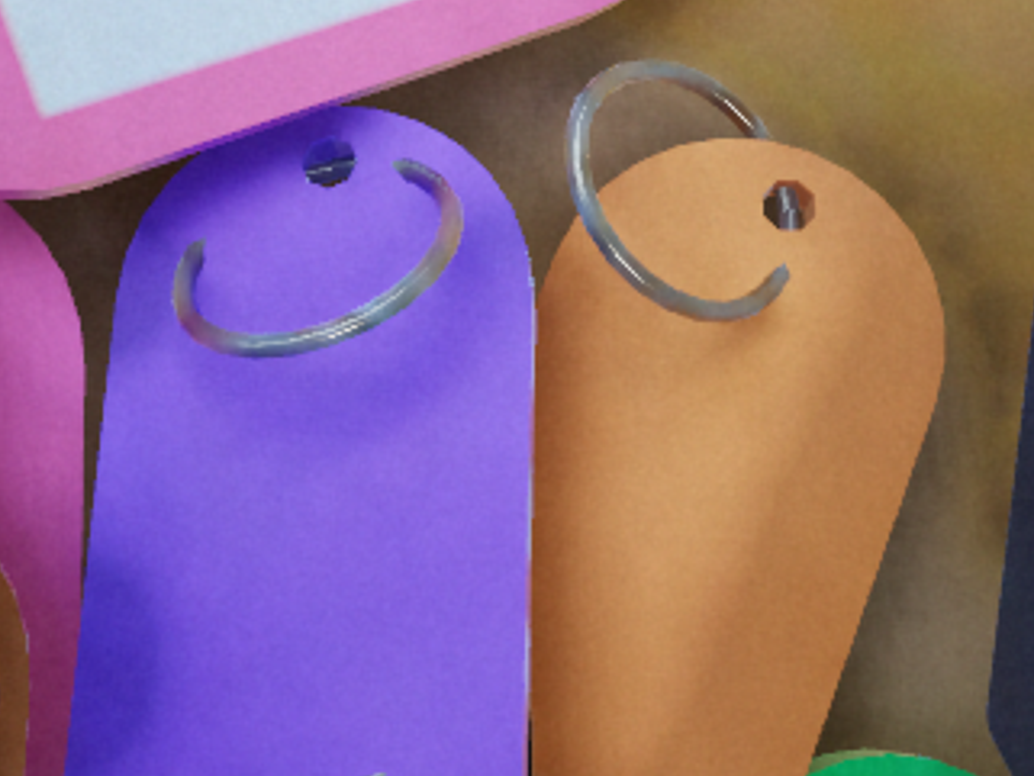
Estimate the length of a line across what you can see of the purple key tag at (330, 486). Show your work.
Physical size ≈ 2.1 cm
Endpoints: (96, 482), (530, 490)
Size in pixels = √((530 − 96)² + (490 − 482)²) = 434 px
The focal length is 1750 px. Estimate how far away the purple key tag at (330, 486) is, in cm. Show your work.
Depth = focal length × physical size ÷ size in pixels = 1750 × 2.1 ÷ 434 = 8.5 cm
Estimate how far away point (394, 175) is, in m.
0.09
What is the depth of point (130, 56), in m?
0.09
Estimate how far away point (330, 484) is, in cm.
8.4
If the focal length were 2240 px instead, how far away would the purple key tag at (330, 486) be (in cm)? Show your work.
Depth = focal length × physical size ÷ size in pixels = 2240 × 2.1 ÷ 434 = 10.8 cm
